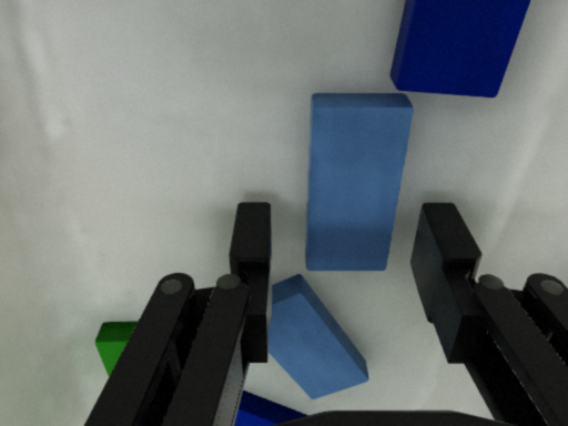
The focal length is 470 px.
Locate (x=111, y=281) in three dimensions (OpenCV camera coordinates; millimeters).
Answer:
(-46, 18, 127)

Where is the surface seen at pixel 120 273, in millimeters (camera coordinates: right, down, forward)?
(-43, 16, 126)

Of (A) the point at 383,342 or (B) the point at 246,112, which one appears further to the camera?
(A) the point at 383,342

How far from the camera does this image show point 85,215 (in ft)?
0.38

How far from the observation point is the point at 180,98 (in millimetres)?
98

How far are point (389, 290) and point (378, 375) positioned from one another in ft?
0.12

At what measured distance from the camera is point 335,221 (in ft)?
0.35

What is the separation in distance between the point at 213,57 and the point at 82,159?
38 mm

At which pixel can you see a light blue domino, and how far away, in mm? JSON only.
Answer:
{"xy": [368, 149], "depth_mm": 96}

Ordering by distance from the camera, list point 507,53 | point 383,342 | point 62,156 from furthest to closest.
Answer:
point 383,342, point 62,156, point 507,53

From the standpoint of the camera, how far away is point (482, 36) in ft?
0.27

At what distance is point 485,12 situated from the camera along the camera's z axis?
0.266 feet

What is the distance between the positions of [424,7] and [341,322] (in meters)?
0.09

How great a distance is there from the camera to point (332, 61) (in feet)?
0.31

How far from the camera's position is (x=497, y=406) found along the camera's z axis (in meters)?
0.08

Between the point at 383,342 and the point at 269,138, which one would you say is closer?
the point at 269,138

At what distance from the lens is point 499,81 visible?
0.289 ft
